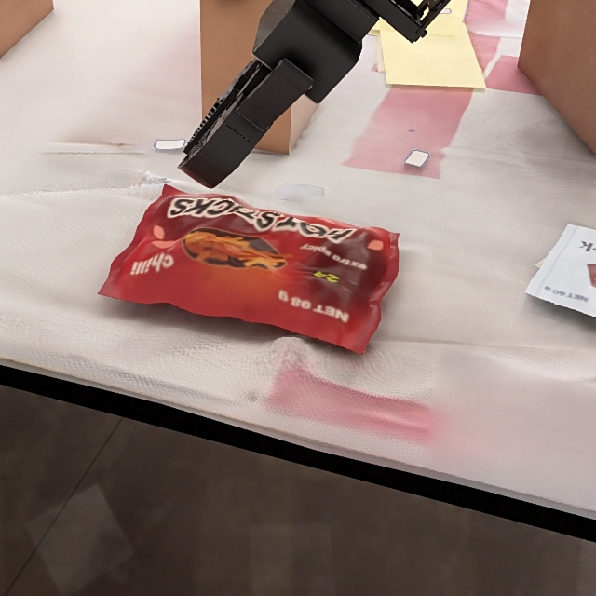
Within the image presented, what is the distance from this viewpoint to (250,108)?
568mm

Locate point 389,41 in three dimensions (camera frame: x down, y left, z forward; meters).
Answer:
(-0.317, -0.113, 1.083)

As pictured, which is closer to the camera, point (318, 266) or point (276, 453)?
point (276, 453)

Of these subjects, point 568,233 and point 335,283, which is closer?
point 335,283

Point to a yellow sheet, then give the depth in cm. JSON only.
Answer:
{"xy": [444, 62], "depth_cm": 103.7}

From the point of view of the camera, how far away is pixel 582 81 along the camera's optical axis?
891 mm

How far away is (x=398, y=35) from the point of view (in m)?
1.099

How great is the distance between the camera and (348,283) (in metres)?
0.649

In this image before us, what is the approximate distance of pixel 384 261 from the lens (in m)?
0.683

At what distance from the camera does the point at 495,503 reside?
0.568 metres

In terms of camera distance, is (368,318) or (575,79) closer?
(368,318)

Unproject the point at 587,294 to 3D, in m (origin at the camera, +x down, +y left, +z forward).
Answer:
(-0.002, -0.219, 0.663)

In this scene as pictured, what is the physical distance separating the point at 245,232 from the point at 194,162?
0.089 metres

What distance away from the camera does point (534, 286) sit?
2.225 feet

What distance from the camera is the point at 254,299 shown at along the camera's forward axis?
631mm

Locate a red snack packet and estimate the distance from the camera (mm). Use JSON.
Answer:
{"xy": [296, 283], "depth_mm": 632}

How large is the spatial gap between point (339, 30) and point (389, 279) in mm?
202

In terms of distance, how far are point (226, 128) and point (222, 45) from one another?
0.264m

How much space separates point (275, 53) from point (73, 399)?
0.287 m
